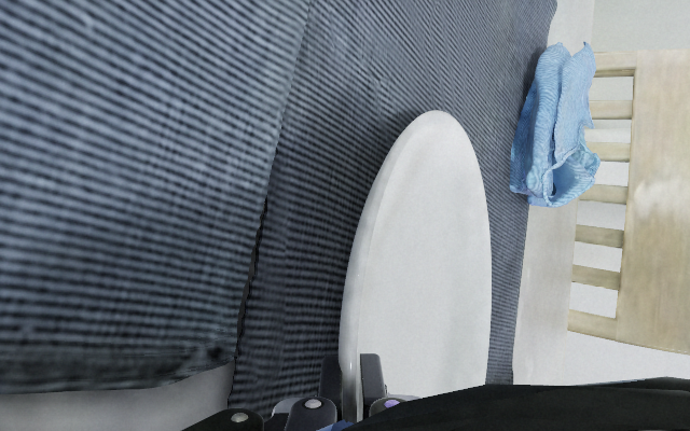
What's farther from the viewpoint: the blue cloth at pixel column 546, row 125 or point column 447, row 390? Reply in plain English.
The blue cloth at pixel column 546, row 125 lies farther out.

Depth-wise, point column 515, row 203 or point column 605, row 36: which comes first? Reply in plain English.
I'd say point column 515, row 203.

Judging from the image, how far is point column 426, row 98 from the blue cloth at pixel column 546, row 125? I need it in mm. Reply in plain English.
I'd say 141 millimeters.

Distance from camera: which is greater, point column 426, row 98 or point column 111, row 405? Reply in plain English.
It's point column 426, row 98.

